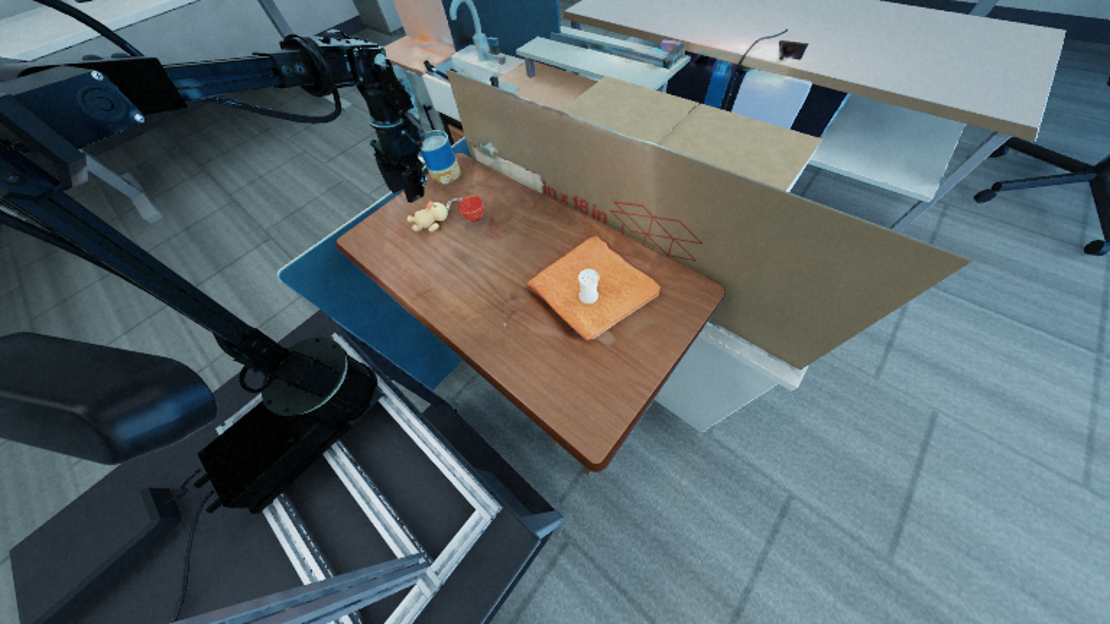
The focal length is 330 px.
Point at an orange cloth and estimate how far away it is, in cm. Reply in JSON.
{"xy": [636, 289], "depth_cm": 50.6}
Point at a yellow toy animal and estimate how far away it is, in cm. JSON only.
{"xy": [432, 214], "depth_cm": 61.3}
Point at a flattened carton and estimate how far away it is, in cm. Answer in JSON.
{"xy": [811, 254], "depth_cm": 38.3}
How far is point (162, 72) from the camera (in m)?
0.223
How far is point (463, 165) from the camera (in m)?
0.719
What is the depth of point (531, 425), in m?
1.106
